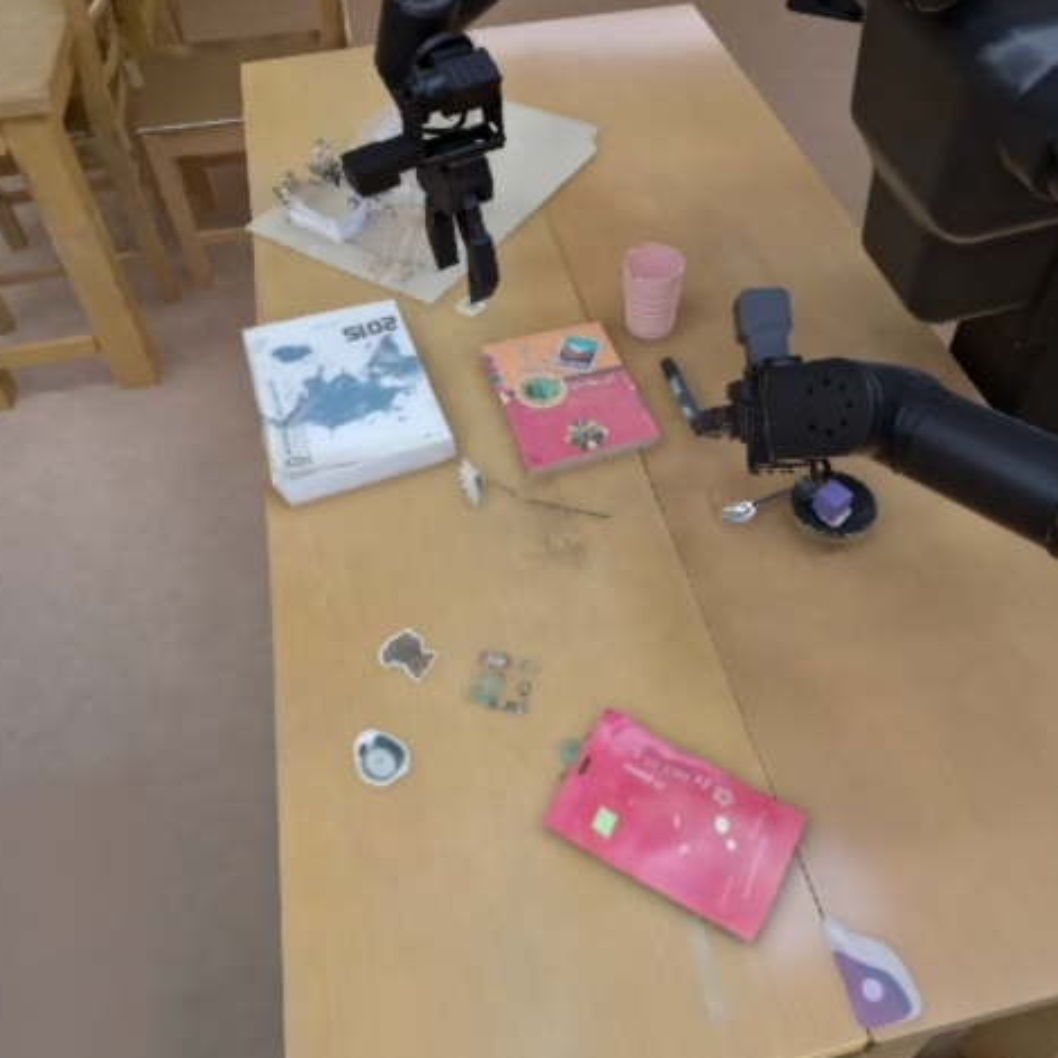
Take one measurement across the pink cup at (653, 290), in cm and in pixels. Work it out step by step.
Physical size ≈ 12.4 cm
Edges: (653, 243), (653, 339)
Size in the image = 339 - 243 = 96 px
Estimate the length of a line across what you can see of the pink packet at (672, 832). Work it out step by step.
Physical size ≈ 12.1 cm
Edges: (646, 882), (710, 765)
Size in the image = √((710 - 646)² + (882 - 765)²) = 133 px
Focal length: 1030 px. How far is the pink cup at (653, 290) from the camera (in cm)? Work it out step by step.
Depth = focal length × physical size / size in the image = 1030 × 12.4 / 96 = 133.0 cm
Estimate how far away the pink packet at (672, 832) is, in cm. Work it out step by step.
Depth = focal length × physical size / size in the image = 1030 × 12.1 / 133 = 93.7 cm
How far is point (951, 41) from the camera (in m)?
0.893
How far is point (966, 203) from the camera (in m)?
0.954
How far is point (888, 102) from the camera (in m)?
1.020
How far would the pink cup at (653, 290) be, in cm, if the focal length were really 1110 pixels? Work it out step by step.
Depth = focal length × physical size / size in the image = 1110 × 12.4 / 96 = 143.4 cm
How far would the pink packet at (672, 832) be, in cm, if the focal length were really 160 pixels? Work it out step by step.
Depth = focal length × physical size / size in the image = 160 × 12.1 / 133 = 14.6 cm
